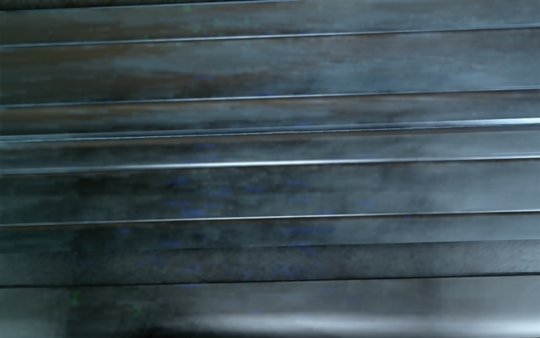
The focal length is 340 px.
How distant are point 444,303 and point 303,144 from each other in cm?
3.3

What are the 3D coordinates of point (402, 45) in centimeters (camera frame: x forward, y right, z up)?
(4.3, 1.7, 1.5)

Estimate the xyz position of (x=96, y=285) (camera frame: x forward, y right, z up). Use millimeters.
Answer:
(52, -26, -18)

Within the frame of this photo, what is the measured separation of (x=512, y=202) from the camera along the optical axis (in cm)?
4.7

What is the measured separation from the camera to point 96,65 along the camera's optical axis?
44mm

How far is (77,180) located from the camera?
4.7cm

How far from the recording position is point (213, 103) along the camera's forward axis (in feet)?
0.147

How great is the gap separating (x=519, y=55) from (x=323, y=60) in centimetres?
2.4

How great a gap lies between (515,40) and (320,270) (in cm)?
4.0

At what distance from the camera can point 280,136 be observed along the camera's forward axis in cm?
4.5

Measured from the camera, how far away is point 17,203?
4.8 cm

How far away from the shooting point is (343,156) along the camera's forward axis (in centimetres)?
4.6

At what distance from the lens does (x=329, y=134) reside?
4.5 centimetres

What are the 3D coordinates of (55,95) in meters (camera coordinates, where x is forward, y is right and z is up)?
(0.045, -0.028, 0.010)

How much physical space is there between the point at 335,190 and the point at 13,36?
0.150 feet

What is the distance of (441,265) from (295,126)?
0.030 meters

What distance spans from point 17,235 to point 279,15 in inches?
1.85

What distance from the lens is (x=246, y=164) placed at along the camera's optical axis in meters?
0.046
